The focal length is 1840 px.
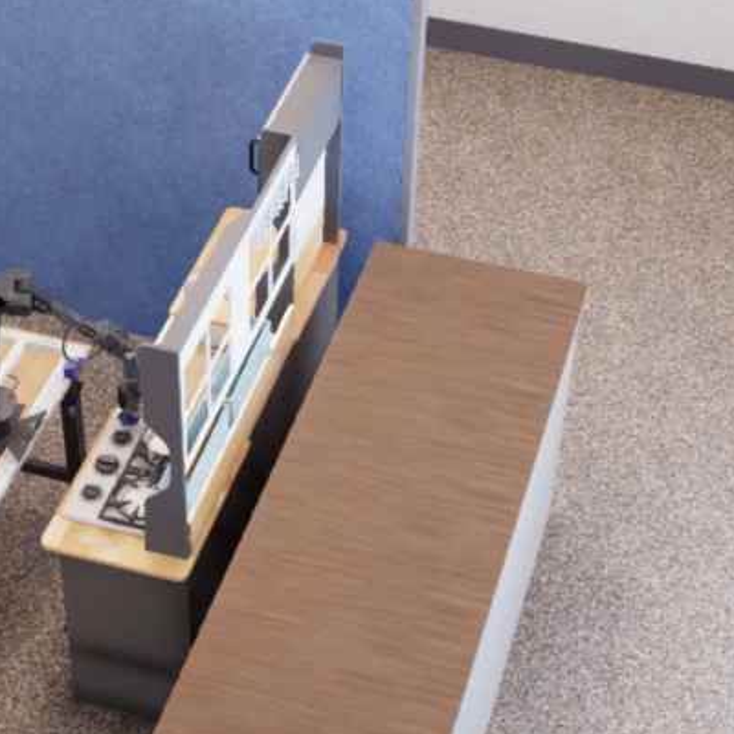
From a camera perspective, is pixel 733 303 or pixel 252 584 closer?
pixel 252 584

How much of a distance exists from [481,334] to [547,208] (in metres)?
1.508

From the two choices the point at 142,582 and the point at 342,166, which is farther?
the point at 342,166

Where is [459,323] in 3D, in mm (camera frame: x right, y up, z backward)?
(189, 88, -3741)

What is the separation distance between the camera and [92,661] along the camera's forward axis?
12.250 ft

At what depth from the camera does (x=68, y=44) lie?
4108mm

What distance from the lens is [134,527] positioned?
3474mm

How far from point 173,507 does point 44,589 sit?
0.833 metres

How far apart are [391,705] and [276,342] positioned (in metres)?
0.977

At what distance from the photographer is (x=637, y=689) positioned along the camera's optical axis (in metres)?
3.918

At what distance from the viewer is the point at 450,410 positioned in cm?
355.2

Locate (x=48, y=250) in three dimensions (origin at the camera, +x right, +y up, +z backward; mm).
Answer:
(-789, 289, -4541)

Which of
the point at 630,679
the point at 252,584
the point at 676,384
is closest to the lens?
the point at 252,584

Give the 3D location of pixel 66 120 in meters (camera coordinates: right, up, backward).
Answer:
(-0.696, 0.572, -4.252)

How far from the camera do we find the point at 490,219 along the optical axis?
5106 mm

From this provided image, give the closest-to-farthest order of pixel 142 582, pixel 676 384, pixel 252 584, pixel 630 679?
pixel 252 584 → pixel 142 582 → pixel 630 679 → pixel 676 384

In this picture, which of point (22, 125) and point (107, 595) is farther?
point (22, 125)

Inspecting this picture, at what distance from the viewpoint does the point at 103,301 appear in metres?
4.605

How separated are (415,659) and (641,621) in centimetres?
109.4

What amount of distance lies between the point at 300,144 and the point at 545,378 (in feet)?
2.200

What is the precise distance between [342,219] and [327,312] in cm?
21.9

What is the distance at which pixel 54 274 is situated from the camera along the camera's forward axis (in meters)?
4.590

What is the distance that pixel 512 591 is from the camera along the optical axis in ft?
12.210
